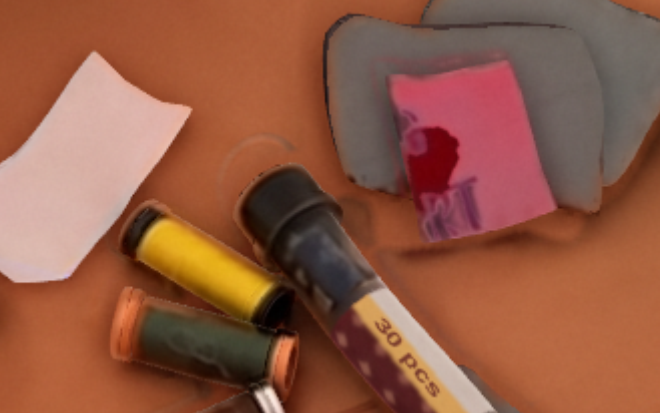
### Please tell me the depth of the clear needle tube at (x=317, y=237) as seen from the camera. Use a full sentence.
By my estimate, the clear needle tube at (x=317, y=237) is 1.64 meters from the camera.

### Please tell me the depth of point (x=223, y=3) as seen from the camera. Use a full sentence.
By my estimate, point (x=223, y=3) is 1.72 meters from the camera.

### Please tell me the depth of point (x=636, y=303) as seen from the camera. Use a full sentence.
By my estimate, point (x=636, y=303) is 1.66 meters from the camera.

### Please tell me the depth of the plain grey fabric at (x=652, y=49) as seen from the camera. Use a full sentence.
By my estimate, the plain grey fabric at (x=652, y=49) is 1.69 meters from the camera.

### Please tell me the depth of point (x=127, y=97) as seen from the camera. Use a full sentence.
By my estimate, point (x=127, y=97) is 1.69 meters from the camera.

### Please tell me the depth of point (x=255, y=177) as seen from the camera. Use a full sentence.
By my estimate, point (x=255, y=177) is 1.65 meters from the camera.

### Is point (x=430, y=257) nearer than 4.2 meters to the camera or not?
yep

